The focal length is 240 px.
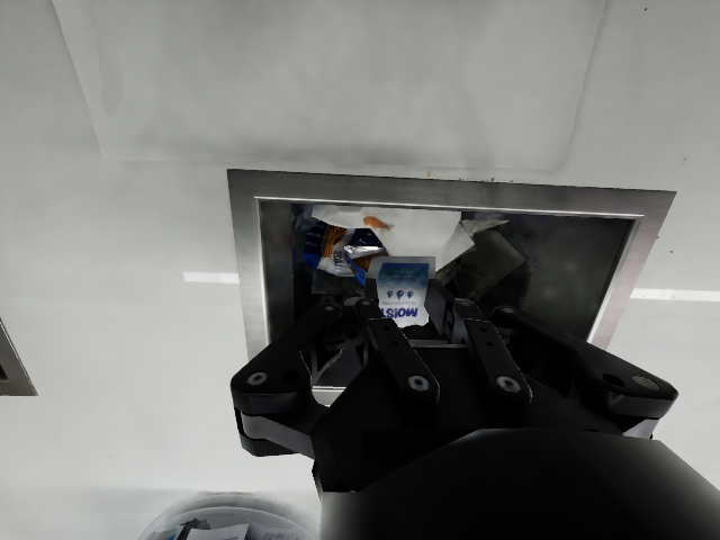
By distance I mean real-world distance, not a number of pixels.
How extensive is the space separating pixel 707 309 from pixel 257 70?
35.6cm

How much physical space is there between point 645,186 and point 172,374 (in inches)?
14.57

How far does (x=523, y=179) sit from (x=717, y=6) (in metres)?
0.120

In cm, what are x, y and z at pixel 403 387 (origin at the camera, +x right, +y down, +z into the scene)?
(1.2, 3.2, 6.4)

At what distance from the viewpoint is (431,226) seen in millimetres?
303

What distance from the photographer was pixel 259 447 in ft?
0.240

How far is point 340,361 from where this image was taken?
0.234m

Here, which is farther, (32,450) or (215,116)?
(32,450)

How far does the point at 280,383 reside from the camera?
0.230 feet

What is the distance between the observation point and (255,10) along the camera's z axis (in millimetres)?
120

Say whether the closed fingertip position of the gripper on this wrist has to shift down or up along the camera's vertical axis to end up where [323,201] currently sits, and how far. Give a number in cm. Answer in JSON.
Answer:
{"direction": "up", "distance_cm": 5.9}

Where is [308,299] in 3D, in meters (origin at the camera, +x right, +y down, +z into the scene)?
(-0.109, 0.064, 0.504)

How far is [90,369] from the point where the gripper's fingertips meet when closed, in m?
0.258

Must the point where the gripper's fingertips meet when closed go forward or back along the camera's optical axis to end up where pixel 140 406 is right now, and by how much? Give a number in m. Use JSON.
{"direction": "forward", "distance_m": 0.038}

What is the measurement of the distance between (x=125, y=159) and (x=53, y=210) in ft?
0.210

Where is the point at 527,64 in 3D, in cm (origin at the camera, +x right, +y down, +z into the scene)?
(9.3, -11.4, 13.1)

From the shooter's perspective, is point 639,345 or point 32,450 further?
point 32,450

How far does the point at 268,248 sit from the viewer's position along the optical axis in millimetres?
174

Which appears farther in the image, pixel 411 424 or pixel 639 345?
pixel 639 345

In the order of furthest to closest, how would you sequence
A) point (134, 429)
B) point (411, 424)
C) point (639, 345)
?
point (134, 429)
point (639, 345)
point (411, 424)

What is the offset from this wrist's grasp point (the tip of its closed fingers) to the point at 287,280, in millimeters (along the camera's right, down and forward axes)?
(-98, -4, 62)

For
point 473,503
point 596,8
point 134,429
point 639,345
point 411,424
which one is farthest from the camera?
point 134,429

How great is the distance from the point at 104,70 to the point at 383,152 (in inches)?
6.34

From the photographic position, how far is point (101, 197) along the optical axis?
0.152 metres

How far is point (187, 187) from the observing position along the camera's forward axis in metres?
0.150

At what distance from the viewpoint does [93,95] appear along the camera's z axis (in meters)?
0.134

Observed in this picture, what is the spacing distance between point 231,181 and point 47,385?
24.1 centimetres
